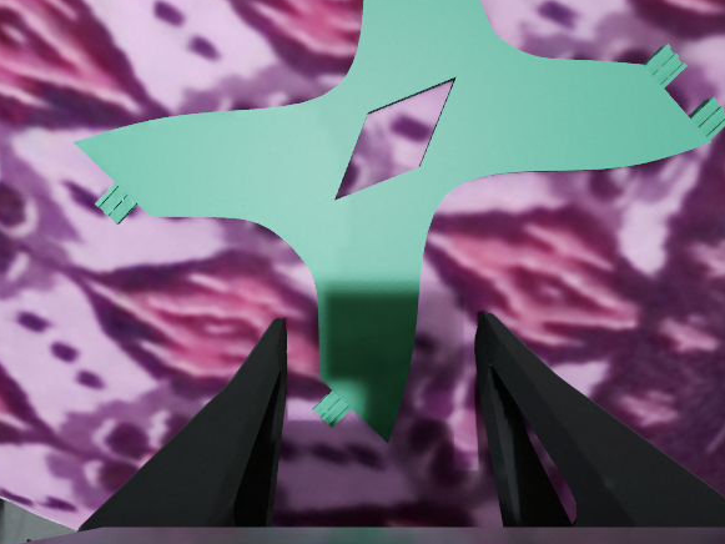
Q1. Can you tell if the spot at x=520, y=468 is closer to the camera than the spot at x=389, y=378? Return JSON.
A1. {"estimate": true}

Q2. What is the distance between the spot at x=477, y=373 and the spot at x=327, y=343, measured point to point (inches)? Return JSON.
A2. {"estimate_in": 1.8}

Q3. The spot at x=633, y=126: less than 9 inches from camera? Return JSON.
A3. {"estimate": true}

Q4. Give me the depth of the spot at x=477, y=373. [inches] Return JSON.
A4. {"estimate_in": 5.5}

Q5. From the spot at x=389, y=378, how far is the spot at x=520, y=468 (inches)? Return JSON.
A5. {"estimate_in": 1.7}

Q6. The spot at x=572, y=125 — depth (inches)? Return JSON.
A6. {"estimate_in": 5.2}

